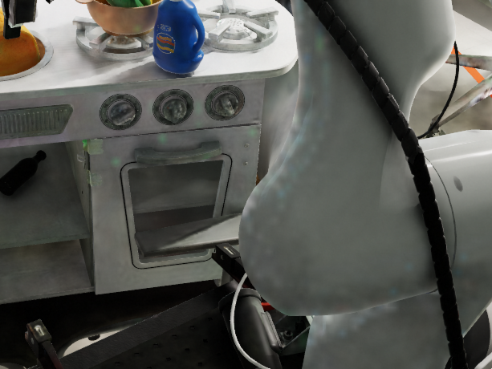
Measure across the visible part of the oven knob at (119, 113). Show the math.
True size ≈ 3.3 cm
Edge pixels: (110, 113), (134, 113)
Size in the image = 134 − 110 = 24 px
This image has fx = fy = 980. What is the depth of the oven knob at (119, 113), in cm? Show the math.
Distance = focal length × true size / size in the image = 980 × 3.3 / 24 = 134.8 cm
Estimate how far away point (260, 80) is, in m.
1.388
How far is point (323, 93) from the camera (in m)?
0.653
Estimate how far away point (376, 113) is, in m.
0.635
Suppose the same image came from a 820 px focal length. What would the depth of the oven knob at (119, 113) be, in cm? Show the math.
Distance = focal length × true size / size in the image = 820 × 3.3 / 24 = 112.8 cm
